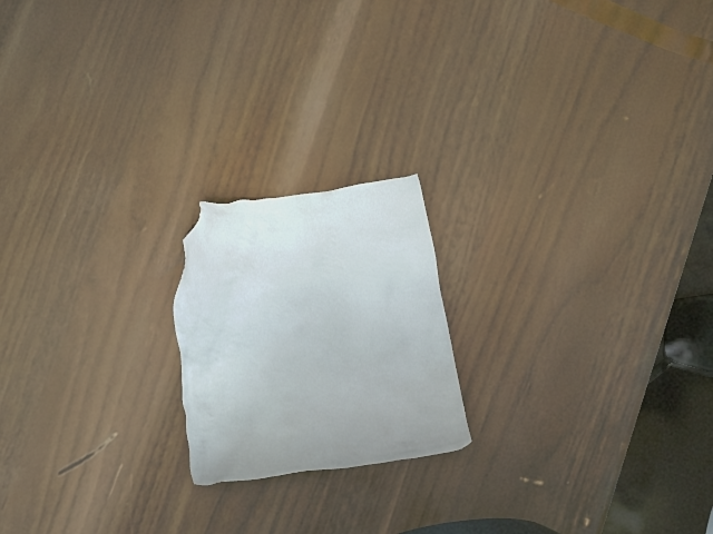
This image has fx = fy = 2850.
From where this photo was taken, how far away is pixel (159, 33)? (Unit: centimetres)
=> 159
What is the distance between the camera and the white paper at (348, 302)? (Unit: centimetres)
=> 155
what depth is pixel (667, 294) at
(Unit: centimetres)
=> 155
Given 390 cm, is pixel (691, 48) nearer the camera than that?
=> Yes
